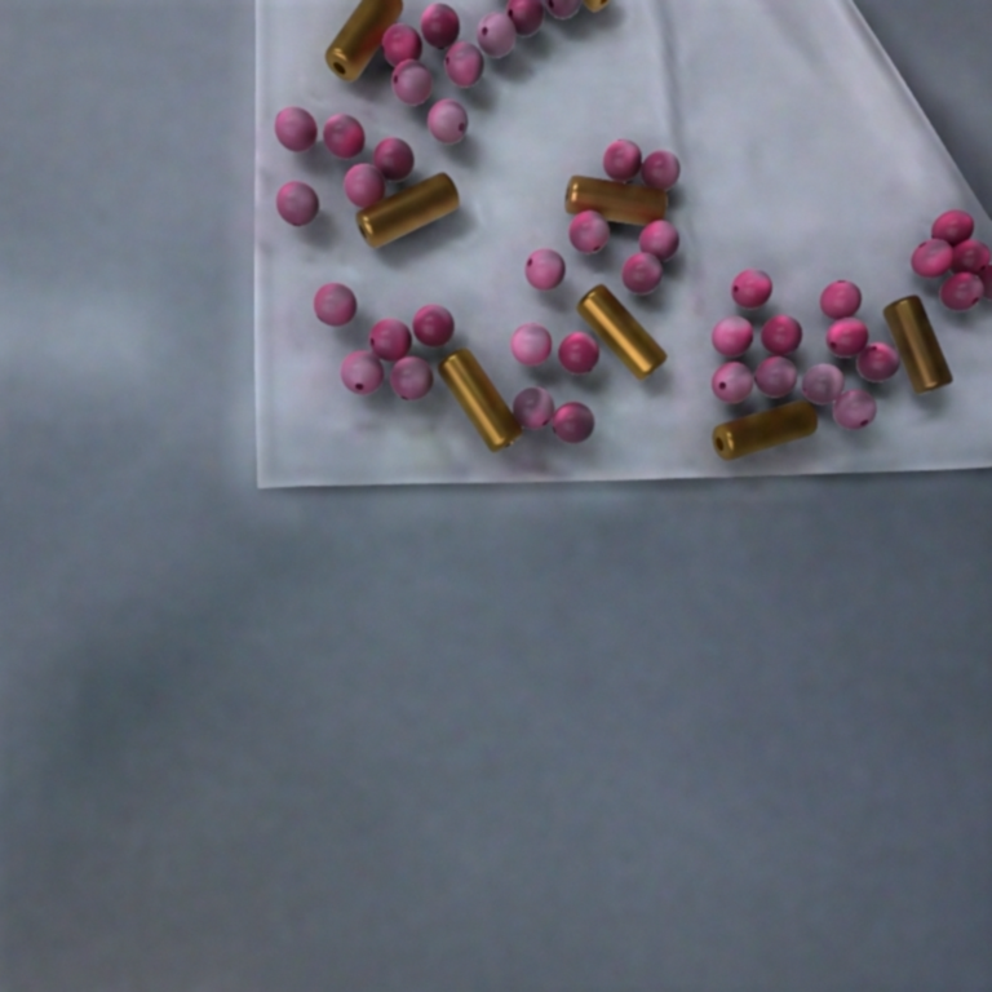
What's the range from the camera to the gold tube @ (614, 317)? I need it in m.

0.145 meters

Give me the depth of the pink bead @ (944, 229). I need it in m.

0.160 meters

Estimate the actual length of the gold tube @ (614, 317). I need it in m.

0.020 meters

